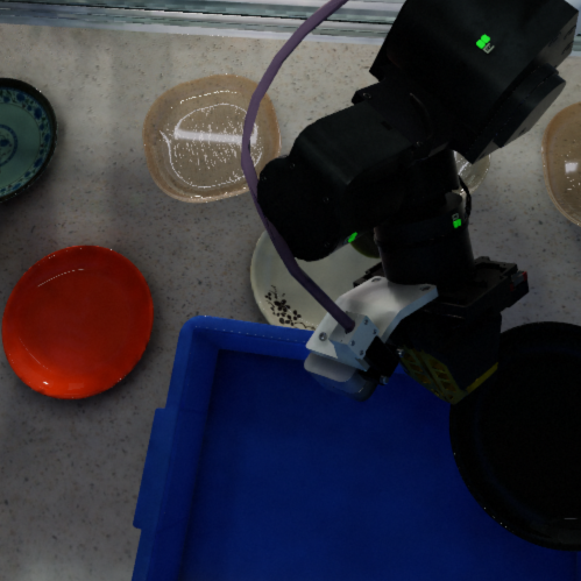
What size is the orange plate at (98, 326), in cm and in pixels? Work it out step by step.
Real span ≈ 15.1 cm
Opposite edges: (77, 245), (77, 399)
Span in pixels = 399 - 245 = 154 px
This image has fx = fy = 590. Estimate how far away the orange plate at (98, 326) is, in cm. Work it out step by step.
Depth = focal length × real span / span in pixels = 590 × 15.1 / 154 = 57.9 cm
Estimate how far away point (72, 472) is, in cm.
55.6
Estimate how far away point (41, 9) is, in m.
0.726
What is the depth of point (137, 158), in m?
0.639
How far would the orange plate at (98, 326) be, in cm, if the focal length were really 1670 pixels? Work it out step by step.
Depth = focal length × real span / span in pixels = 1670 × 15.1 / 154 = 163.7 cm
